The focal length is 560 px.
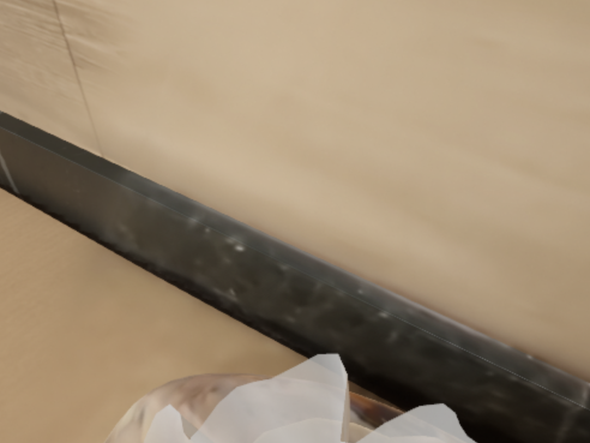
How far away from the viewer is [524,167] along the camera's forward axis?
0.224 m

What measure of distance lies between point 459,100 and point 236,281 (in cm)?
21.2

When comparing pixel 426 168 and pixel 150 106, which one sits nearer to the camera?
pixel 426 168

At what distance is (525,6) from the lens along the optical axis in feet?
0.638

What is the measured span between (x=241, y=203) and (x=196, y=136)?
0.162ft

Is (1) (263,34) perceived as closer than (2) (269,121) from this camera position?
Yes

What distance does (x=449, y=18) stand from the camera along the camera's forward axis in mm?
215

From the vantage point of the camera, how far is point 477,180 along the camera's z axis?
9.52 inches

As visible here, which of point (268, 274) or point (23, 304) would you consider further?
point (23, 304)

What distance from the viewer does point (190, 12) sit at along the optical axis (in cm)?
30.3

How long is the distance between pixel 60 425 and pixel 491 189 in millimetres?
280

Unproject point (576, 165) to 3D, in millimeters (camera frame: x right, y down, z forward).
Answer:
(109, -22, 210)

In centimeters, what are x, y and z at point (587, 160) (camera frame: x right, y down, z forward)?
(11.1, -2.3, 20.6)

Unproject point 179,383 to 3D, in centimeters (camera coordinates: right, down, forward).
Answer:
(-4.4, 6.2, 21.6)

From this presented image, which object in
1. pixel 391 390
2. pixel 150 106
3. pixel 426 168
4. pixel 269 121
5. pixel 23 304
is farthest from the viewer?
pixel 23 304

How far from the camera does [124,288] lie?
1.401 ft

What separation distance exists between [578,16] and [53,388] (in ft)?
1.143

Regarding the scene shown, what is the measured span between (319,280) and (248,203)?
0.230ft

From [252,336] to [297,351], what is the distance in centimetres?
3.3

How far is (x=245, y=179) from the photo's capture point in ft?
1.139

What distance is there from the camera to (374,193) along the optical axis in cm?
28.5

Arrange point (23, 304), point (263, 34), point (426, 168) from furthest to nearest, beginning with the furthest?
1. point (23, 304)
2. point (263, 34)
3. point (426, 168)

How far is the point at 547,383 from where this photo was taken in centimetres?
26.0
